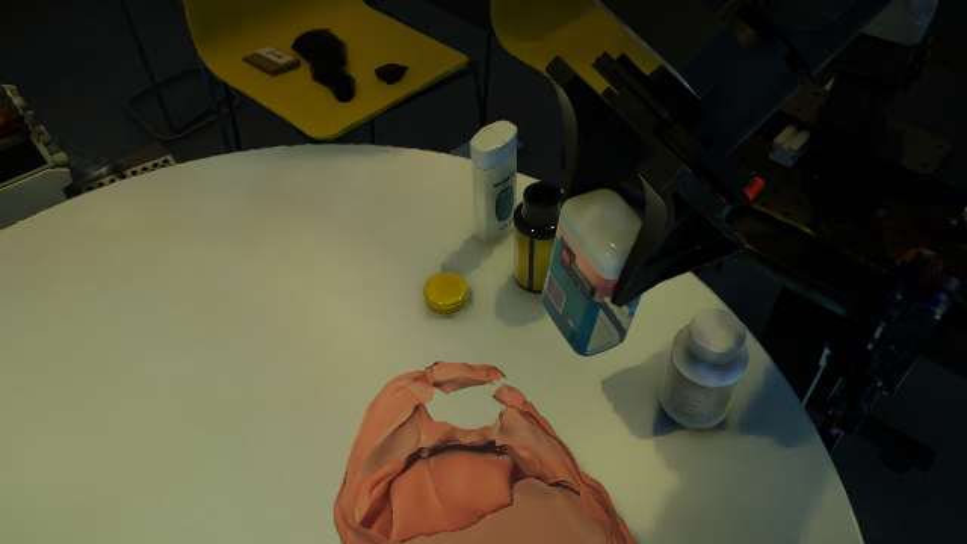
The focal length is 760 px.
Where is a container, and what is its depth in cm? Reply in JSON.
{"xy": [597, 236], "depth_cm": 42.8}
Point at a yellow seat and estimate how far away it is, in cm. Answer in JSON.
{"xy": [231, 27], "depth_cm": 159.4}
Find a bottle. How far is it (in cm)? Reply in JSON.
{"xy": [694, 401], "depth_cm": 57.5}
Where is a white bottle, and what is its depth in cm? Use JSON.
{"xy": [491, 200], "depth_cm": 70.2}
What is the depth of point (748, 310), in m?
2.046
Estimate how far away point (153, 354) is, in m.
0.666
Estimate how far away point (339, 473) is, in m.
0.587
